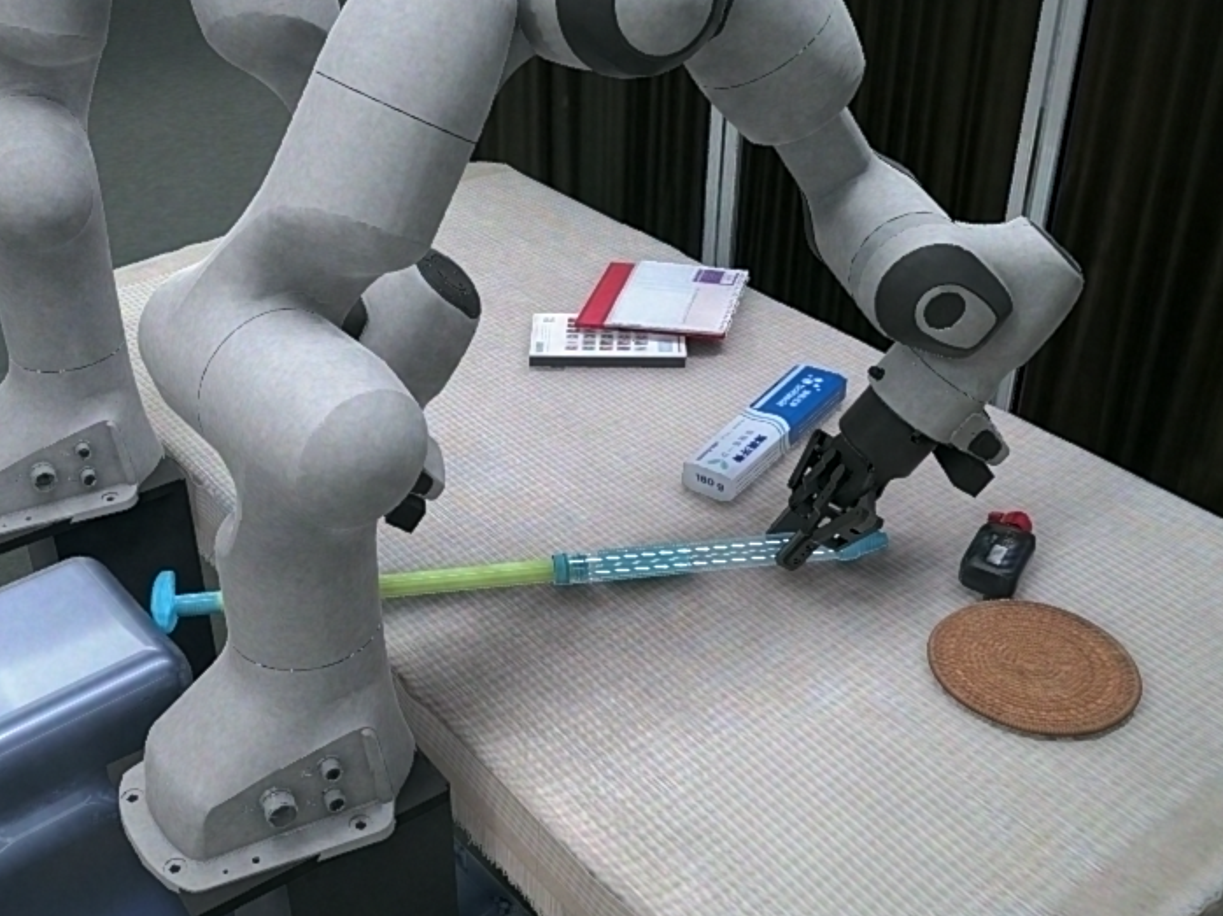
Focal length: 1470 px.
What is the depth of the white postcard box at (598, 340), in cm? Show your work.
True span ≈ 17.0 cm
Opposite edges: (531, 340), (685, 340)
Span in the image = 685 − 531 = 154 px
Distance = focal length × true span ÷ span in the image = 1470 × 17.0 ÷ 154 = 162.3 cm
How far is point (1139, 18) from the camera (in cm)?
167.8
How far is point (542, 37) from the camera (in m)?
0.90
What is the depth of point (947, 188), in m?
1.96
